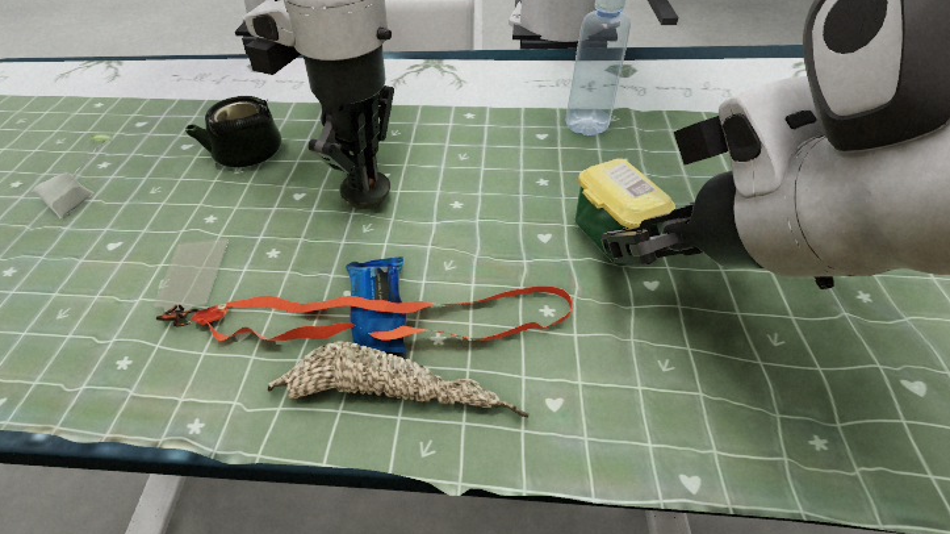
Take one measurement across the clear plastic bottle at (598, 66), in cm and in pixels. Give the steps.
Real size ≈ 15.1 cm
Edge pixels: (587, 135), (608, 11)
Size in the image = √((608 - 587)² + (135 - 11)²) = 126 px
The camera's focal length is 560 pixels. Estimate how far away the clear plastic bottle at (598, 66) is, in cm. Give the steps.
Distance = focal length · real size / size in the image = 560 · 15.1 / 126 = 67.1 cm
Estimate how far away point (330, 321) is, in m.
0.529
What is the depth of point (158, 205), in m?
0.671
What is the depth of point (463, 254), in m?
0.582
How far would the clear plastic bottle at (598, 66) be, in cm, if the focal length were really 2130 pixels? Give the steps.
Distance = focal length · real size / size in the image = 2130 · 15.1 / 126 = 255.3 cm
